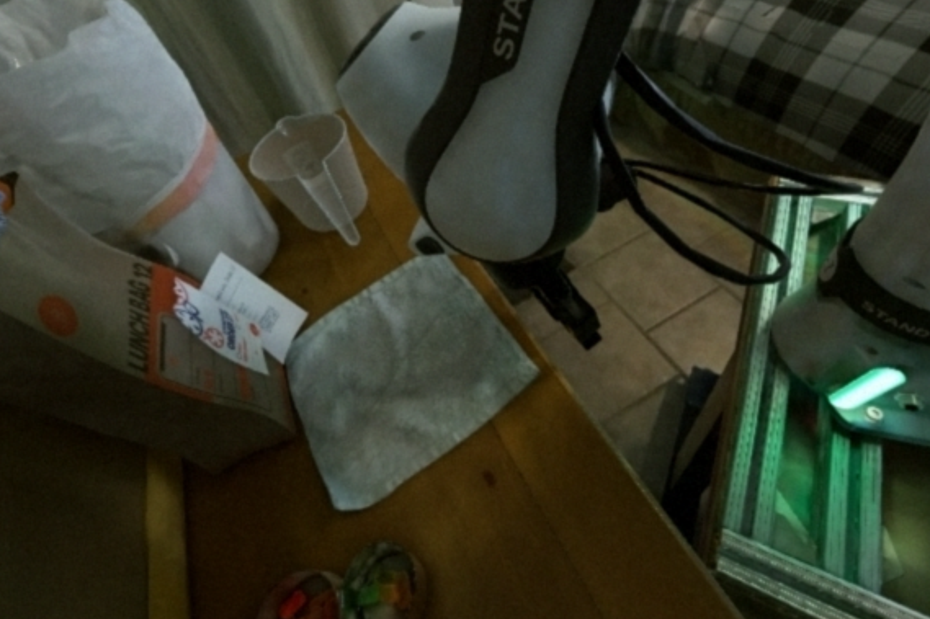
I'm wondering whether the cloth at column 358, row 394 is less wide than 40 centimeters.
[a] No
[b] Yes
b
Would you say the clear plastic measuring pitcher at column 319, row 182 is wider than 6.7 centimeters?
[a] Yes
[b] No
a
Would you say the paper bag at column 7, row 345 or the white trash container at column 51, row 118 is farther from the camera?
[a] the paper bag
[b] the white trash container
b
Which object has the greater depth, the clear plastic measuring pitcher at column 319, row 182 or the cloth at column 358, row 394?
[a] the clear plastic measuring pitcher
[b] the cloth
a
Give an estimate of the overall length of the clear plastic measuring pitcher at column 319, row 182.
[a] 16.2 centimeters
[b] 24.9 centimeters
a
